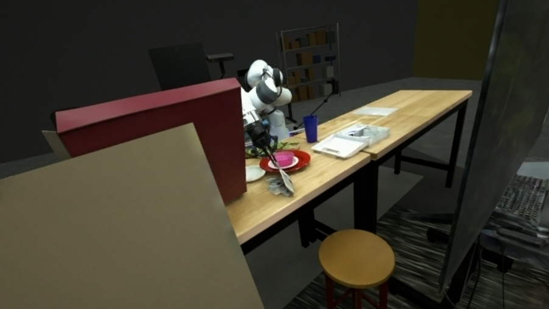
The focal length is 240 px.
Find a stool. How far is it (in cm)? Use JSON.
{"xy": [359, 262], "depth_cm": 102.2}
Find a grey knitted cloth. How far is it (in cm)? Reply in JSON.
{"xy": [281, 185], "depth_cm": 102.2}
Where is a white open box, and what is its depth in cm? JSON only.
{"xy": [338, 146], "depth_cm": 132.5}
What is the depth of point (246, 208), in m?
0.920
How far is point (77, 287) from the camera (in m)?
0.490
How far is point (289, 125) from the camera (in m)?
2.392
